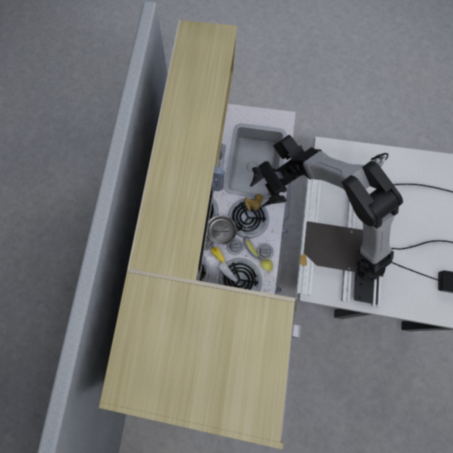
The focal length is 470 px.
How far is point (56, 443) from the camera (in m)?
1.026
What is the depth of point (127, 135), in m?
1.255
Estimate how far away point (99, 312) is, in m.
1.234
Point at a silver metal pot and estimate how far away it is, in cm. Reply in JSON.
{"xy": [221, 225], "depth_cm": 155.1}
